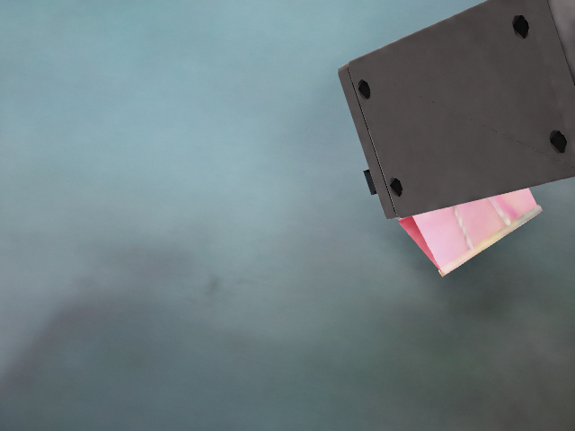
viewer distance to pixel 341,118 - 57.5 cm
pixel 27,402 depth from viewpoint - 52.6 cm
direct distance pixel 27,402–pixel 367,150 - 19.4 cm
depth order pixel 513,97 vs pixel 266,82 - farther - Pixel 266,82
